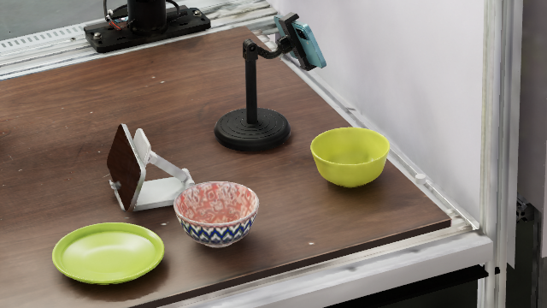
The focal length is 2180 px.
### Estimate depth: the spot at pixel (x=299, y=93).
~11.1 feet.

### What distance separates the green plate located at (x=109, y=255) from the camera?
~9.7 feet.

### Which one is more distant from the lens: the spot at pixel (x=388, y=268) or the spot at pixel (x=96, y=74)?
The spot at pixel (x=96, y=74).

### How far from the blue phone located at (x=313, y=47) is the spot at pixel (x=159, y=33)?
~1.5 feet.

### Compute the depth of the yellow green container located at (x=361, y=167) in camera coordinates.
~10.1 feet.

